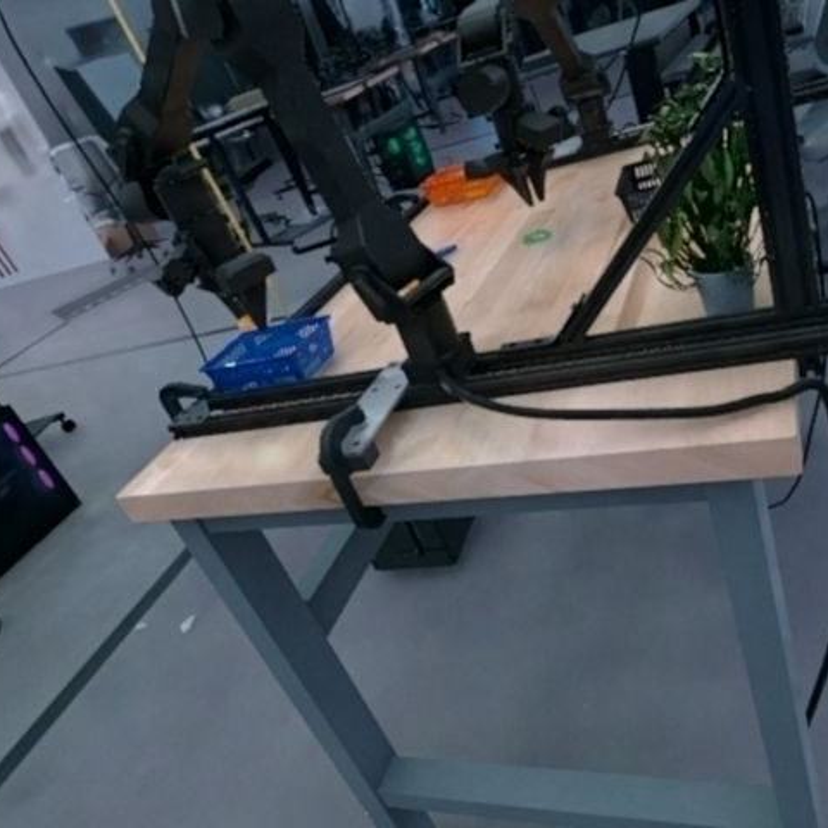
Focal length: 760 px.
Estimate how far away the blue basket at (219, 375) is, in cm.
97.1
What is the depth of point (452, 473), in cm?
70.4
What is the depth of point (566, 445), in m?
0.669
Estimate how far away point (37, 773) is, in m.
1.775
